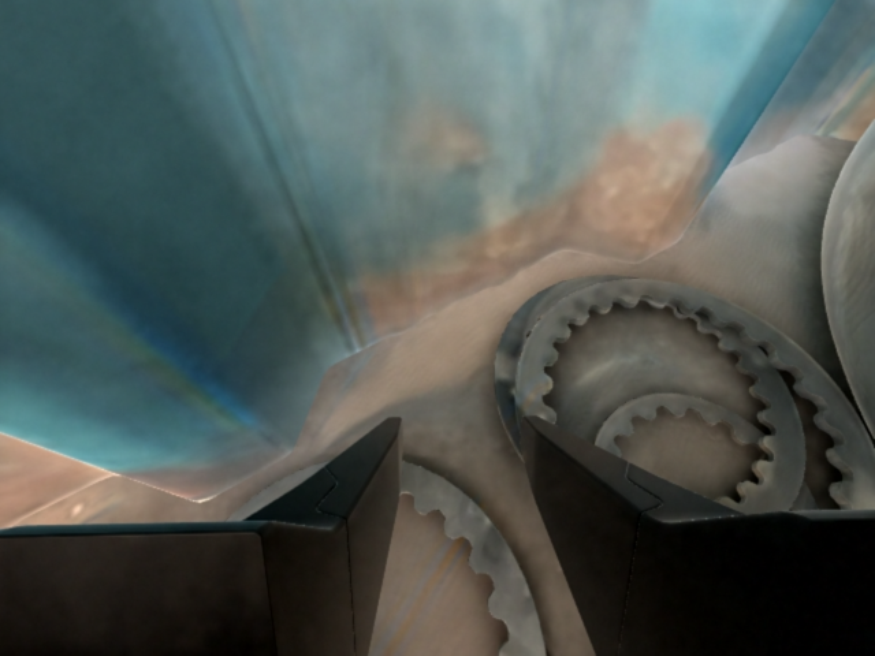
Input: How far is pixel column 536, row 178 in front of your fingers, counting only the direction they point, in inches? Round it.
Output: 2 in more.
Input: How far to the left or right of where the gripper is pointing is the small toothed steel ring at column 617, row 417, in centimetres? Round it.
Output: Approximately 6 cm right.
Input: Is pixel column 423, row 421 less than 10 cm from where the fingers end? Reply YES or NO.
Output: YES.
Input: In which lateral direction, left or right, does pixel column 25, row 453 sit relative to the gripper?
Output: From what I can see, left.
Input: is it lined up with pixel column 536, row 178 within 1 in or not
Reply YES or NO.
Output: NO.
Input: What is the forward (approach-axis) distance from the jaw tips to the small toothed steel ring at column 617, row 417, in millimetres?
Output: About 34 mm.
